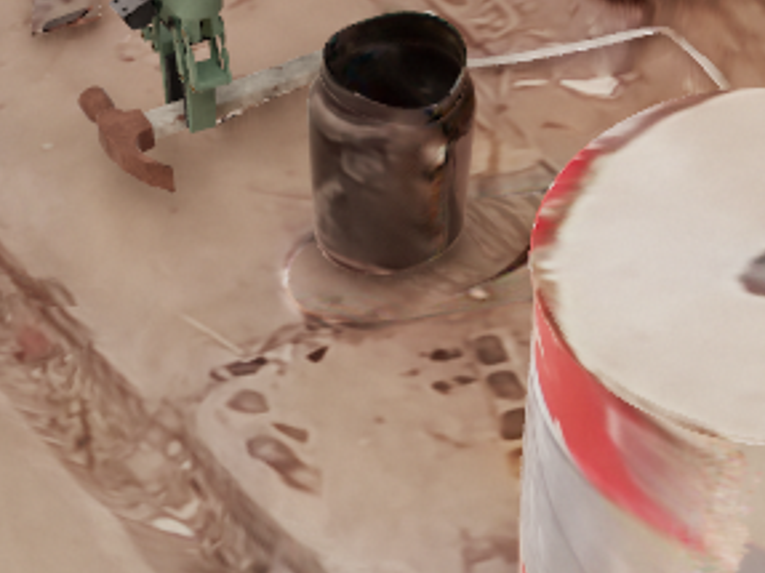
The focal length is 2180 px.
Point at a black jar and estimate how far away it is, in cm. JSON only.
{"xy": [385, 201], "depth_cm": 165.2}
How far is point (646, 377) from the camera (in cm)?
118.7
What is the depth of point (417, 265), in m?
1.719
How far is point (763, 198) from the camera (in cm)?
128.2
